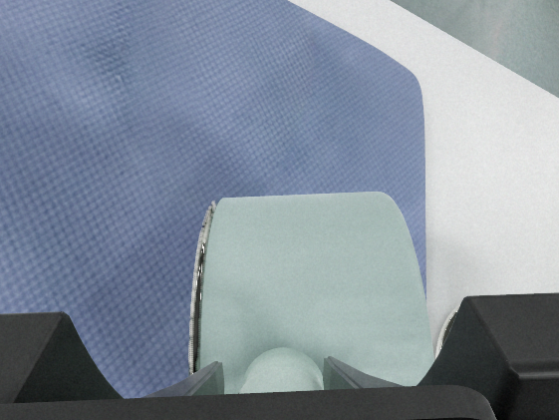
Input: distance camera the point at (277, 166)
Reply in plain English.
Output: Around 0.459 m.
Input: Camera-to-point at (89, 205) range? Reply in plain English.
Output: Maybe 0.369 m.
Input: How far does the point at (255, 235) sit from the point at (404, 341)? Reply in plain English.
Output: Just about 0.073 m.
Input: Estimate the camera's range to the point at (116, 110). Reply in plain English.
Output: Somewhere near 0.402 m.
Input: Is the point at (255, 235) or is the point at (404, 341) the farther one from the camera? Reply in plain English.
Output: The more distant is the point at (255, 235).
